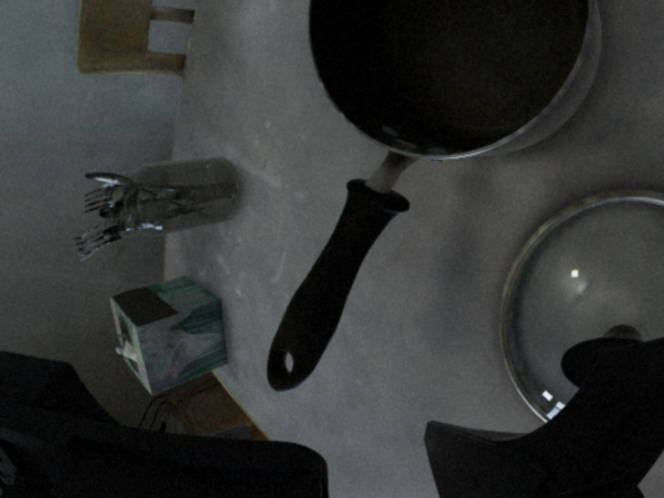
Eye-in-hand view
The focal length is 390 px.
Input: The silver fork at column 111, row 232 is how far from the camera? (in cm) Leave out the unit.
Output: 36.3
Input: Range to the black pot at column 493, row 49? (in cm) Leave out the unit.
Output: 20.9
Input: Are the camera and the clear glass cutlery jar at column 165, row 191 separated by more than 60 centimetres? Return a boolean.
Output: False
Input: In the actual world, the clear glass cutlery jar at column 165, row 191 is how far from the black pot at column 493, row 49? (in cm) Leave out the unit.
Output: 31.2
